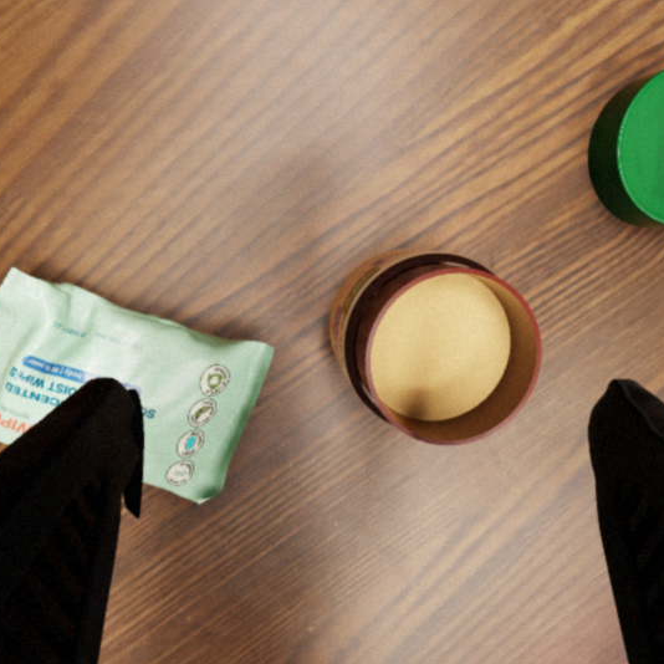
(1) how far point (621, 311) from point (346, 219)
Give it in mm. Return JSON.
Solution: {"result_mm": 139}
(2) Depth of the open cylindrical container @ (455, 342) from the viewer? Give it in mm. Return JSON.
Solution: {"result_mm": 217}
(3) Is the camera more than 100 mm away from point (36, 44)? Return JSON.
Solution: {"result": true}
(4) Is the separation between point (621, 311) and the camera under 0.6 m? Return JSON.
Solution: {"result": true}
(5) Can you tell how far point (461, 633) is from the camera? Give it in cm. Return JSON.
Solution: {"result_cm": 30.7}
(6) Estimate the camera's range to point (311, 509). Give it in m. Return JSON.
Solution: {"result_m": 0.287}
